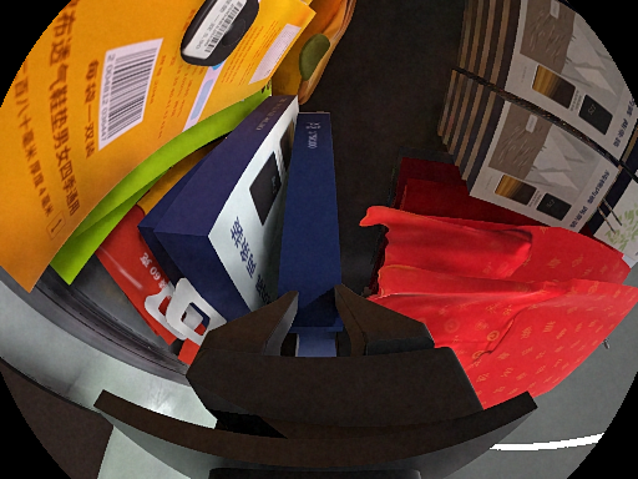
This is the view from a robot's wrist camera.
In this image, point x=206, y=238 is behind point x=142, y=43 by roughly 4.8 cm.
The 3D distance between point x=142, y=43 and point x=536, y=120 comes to 30.4 cm.
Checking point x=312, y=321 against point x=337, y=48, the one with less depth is point x=312, y=321.
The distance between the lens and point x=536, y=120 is 14.8 cm.
